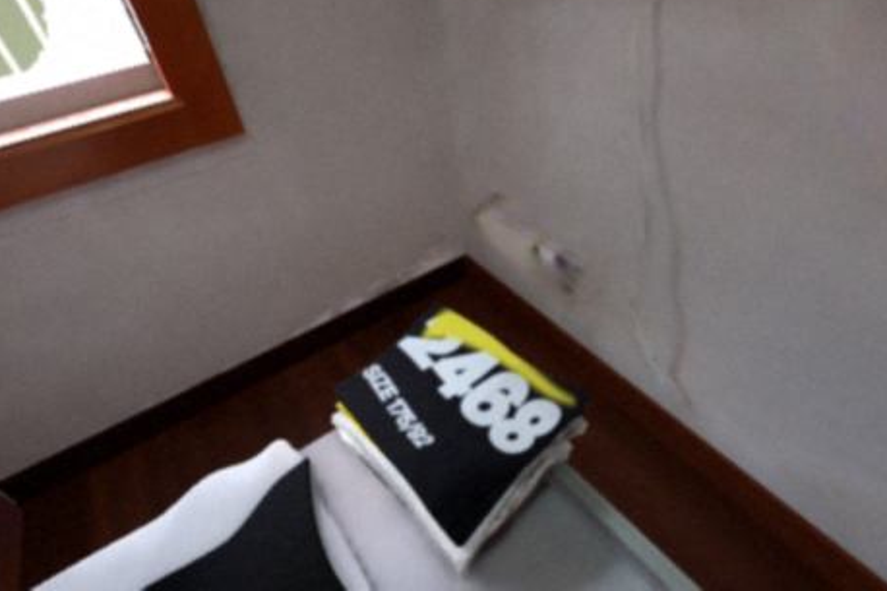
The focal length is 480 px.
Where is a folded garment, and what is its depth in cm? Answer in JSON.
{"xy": [556, 454], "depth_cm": 37.1}
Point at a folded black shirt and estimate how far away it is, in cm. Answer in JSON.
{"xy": [469, 450], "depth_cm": 35.4}
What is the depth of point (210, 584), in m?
0.34
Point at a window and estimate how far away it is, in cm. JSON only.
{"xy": [124, 107], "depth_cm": 94.0}
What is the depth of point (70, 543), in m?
1.15
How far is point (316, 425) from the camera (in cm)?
132.5
